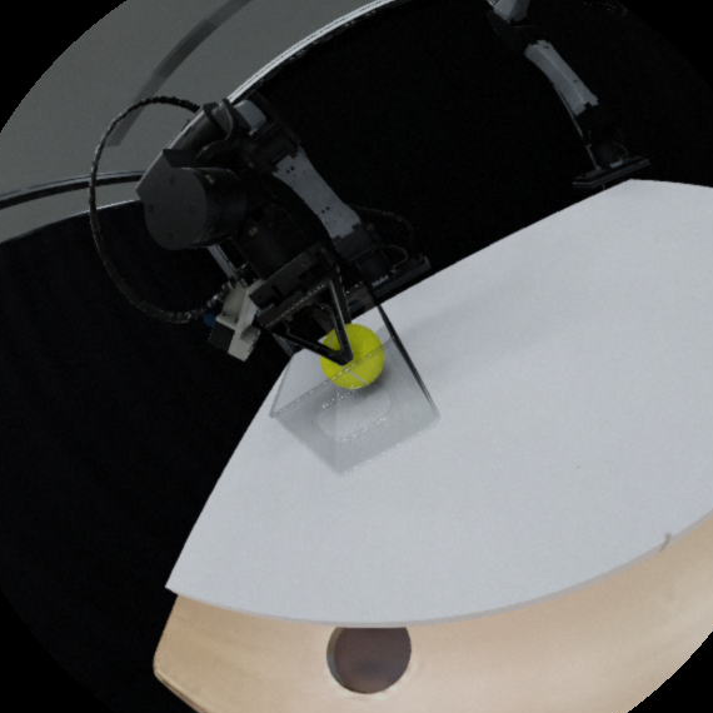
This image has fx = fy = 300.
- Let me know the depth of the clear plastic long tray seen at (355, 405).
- 0.291 m
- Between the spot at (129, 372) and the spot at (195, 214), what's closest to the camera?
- the spot at (195, 214)
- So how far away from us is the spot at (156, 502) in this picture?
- 1.007 m
